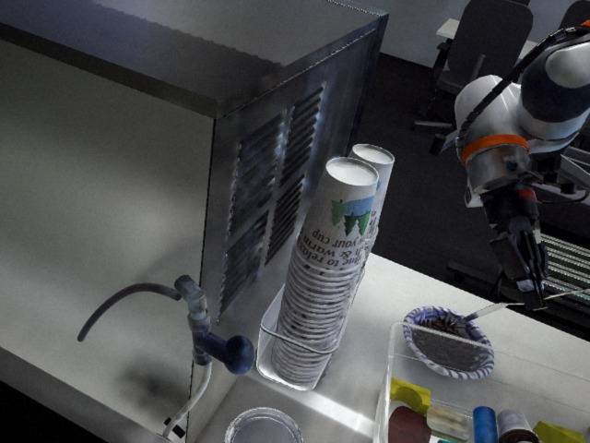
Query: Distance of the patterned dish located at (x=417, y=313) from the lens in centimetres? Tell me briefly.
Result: Close to 80.7 cm.
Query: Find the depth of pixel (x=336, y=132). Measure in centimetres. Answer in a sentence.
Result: Pixel (x=336, y=132) sits about 69.3 cm away.
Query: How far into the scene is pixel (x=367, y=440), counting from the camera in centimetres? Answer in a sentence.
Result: That's 63.8 cm.
